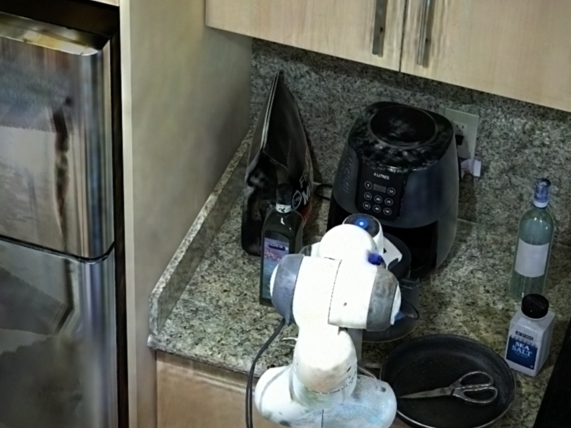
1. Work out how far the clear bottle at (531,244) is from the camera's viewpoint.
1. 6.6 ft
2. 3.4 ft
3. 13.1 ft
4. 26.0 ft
3
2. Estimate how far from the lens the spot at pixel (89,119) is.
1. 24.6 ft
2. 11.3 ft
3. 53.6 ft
2
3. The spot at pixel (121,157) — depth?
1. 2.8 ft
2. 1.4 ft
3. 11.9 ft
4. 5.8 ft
3
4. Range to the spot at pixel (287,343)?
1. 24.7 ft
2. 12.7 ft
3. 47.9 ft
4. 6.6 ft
2
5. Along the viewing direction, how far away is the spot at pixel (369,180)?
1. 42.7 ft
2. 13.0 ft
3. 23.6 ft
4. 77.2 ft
2
